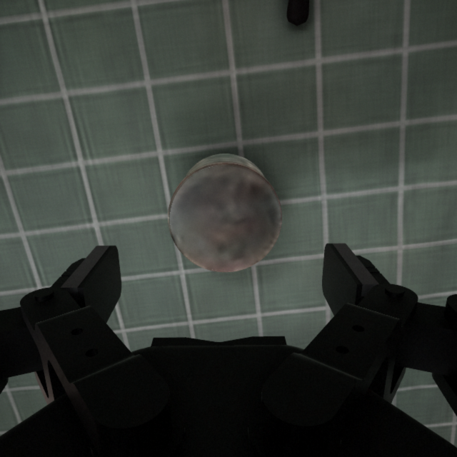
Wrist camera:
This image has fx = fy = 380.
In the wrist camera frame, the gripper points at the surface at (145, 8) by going up.
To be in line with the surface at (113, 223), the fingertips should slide sixty-eight millimetres to the left.
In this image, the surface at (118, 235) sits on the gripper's left.
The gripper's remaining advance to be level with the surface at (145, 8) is eighty-five millimetres.
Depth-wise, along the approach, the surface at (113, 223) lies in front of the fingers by eighty-five millimetres.
